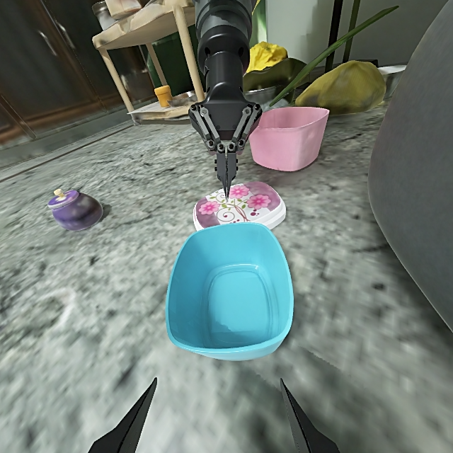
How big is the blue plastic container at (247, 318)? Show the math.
True size: about 13.6 cm
Edge pixels: (229, 223), (229, 360)
Size in the image = 360 - 223 = 137 px
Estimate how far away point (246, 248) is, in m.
0.242
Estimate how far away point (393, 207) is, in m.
0.164
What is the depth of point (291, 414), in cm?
8.8
